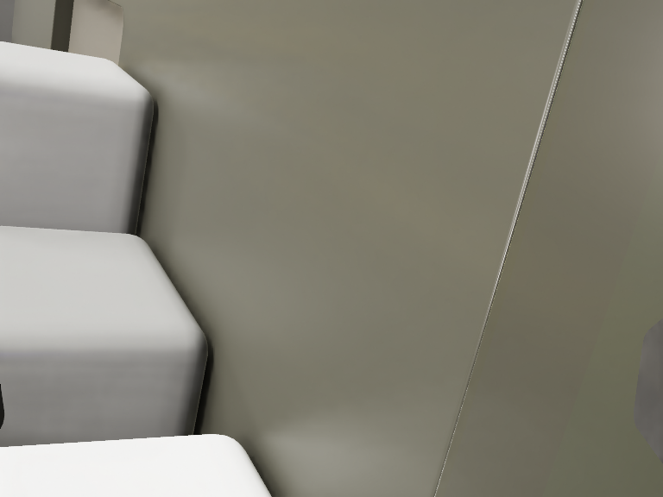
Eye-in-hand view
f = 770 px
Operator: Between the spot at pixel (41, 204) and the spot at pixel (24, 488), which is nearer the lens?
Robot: the spot at pixel (24, 488)
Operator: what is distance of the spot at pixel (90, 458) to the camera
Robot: 0.464 metres
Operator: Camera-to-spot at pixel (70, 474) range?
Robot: 0.447 metres
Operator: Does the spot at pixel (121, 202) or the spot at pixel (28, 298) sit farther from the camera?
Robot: the spot at pixel (121, 202)
